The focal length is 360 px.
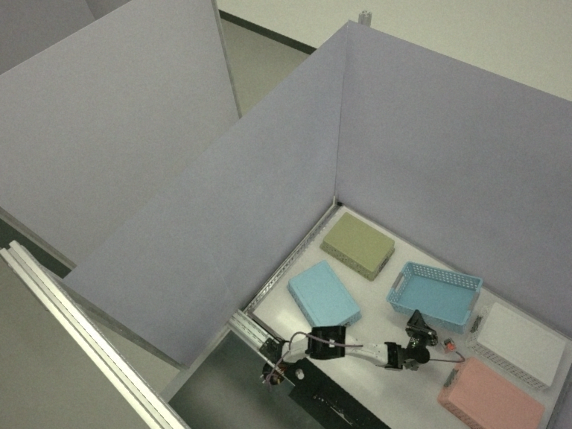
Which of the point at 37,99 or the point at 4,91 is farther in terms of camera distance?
the point at 37,99

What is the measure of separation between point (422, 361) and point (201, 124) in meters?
1.409

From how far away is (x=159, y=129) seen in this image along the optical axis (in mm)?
1611

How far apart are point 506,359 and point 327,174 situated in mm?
999

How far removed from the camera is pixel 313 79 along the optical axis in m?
1.112

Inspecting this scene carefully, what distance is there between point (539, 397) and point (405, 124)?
111.9 centimetres

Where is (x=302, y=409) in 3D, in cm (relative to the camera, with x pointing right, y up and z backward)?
(6.3, -73.5, -137.1)

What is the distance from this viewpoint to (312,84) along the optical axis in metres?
1.125

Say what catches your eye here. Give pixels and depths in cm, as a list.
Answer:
- pink container [474,400]: 127.5 cm
- green container [360,250]: 162.3 cm
- white container [512,336]: 138.1 cm
- blue container [459,309]: 135.8 cm

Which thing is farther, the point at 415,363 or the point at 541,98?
the point at 415,363

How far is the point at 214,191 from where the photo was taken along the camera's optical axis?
0.972 meters

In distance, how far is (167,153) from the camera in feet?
5.665

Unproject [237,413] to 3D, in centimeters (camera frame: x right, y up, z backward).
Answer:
(-18.5, -75.6, -137.8)

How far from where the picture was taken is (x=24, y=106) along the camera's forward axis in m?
1.144

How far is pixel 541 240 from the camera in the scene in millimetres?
1208

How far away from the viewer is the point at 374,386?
4.590ft

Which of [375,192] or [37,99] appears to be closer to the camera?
[37,99]

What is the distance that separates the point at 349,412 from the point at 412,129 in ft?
3.454
